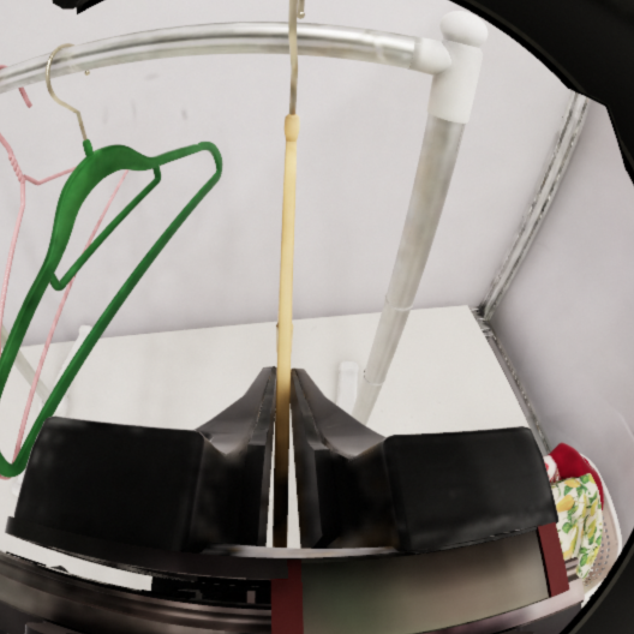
**Who is nearer to the camera, the clothes rack at x=428, y=191 or the yellow hanger at x=286, y=253?**
yellow hanger

**Camera-to-pink hanger at x=12, y=156 range, in centimeters? A rough figure will do. Leave out the unit.**
19

**Guess how far the point at x=73, y=199 is from the lens. Measure in centimeters. A rough figure will do. Leave out the unit.**
21

**Compare the green hanger at x=79, y=177 with the point at x=316, y=89: which one is closer to the camera?**
green hanger at x=79, y=177

**What distance separates the point at x=127, y=368 from the camera, in centimeters? A rough figure will do. Leave out the unit.**
62

**Work out whether the point at x=386, y=47 or the point at x=334, y=502 is the more distant one.**
point at x=386, y=47

**What distance separates the point at x=447, y=207 from the camera, in centimeters? A rough figure will do. Leave out the unit.**
62

